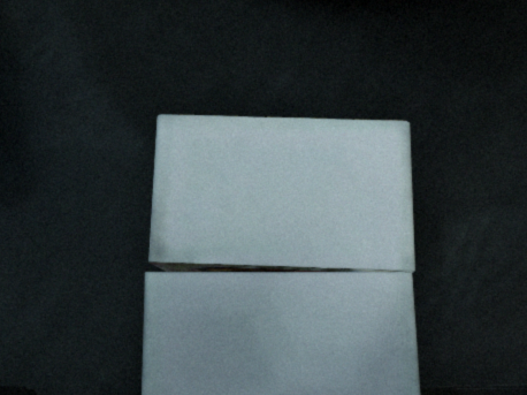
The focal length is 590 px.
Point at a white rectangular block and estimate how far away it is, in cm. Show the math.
Location: (352, 357)
Edge pixels: (142, 355), (417, 355)
Span in pixels = 417 − 142 = 275 px
True span ≈ 3.6 cm
Distance = focal length × true span / span in pixels = 590 × 3.6 / 275 = 7.7 cm
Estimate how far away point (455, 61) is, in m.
0.126
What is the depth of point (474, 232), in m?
0.118
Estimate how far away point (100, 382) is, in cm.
11.4
